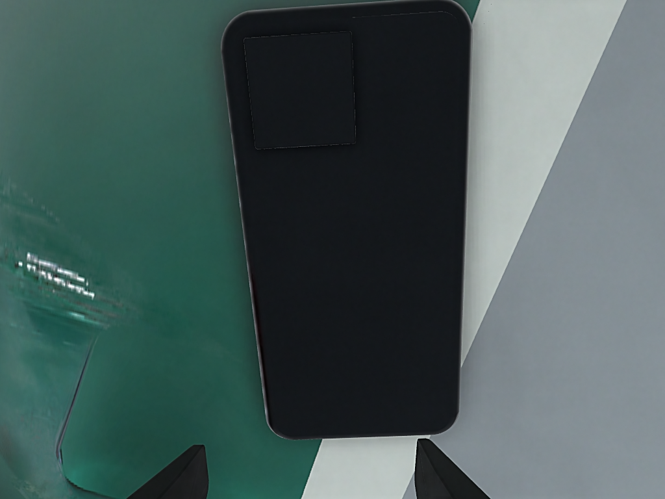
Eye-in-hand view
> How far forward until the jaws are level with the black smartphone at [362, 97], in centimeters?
Approximately 5.7 centimeters.
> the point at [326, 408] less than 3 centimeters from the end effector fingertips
No.
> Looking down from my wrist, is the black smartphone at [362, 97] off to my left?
No.
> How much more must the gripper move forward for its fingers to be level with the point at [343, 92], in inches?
Approximately 2.2 inches.
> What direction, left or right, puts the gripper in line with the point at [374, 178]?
Right.
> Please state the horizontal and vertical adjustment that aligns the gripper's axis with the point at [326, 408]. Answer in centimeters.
0.3 centimeters to the right and 2.8 centimeters down.
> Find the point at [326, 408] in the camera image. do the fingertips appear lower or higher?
Lower.
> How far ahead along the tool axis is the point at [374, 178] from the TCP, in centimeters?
Approximately 5.7 centimeters.
